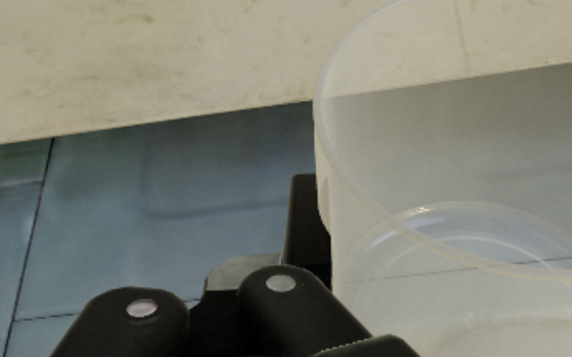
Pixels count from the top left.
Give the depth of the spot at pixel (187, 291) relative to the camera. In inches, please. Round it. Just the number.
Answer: 19
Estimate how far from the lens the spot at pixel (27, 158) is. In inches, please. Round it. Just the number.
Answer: 23
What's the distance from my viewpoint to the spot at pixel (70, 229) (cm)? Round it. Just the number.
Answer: 54
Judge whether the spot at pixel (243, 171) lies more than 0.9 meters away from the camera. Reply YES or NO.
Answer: NO
